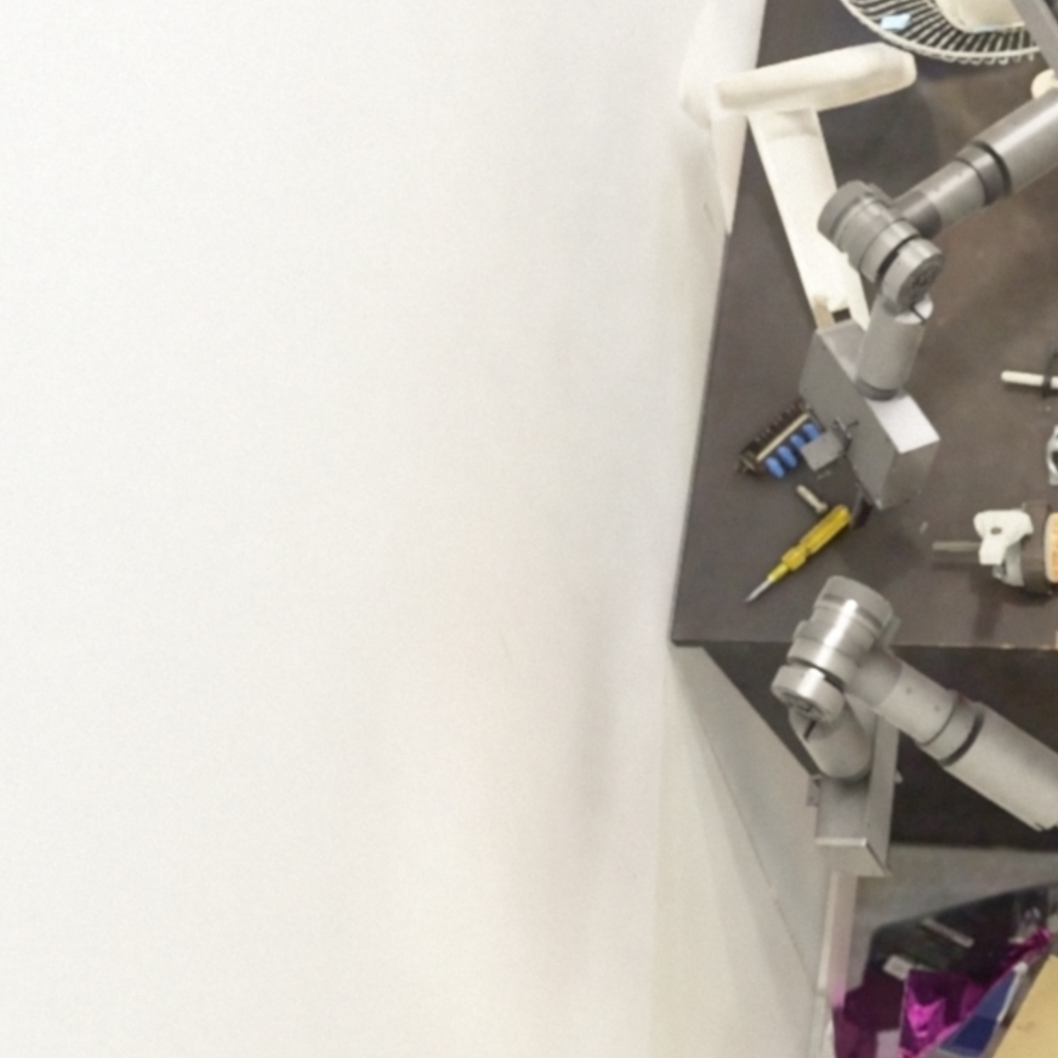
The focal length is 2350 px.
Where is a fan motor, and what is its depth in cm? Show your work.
Pixel: (1041, 536)
Endpoints: (1000, 577), (1034, 501)
Span in pixels = sqrt((1034 - 1000)^2 + (577 - 501)^2) = 83 px
True span ≈ 7.7 cm
Depth = focal length * true span / span in pixels = 2350 * 7.7 / 83 = 218.0 cm
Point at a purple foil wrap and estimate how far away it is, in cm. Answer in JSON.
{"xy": [939, 1014], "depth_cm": 280.8}
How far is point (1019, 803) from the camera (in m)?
1.878
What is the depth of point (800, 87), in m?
2.252
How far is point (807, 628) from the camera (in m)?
1.811
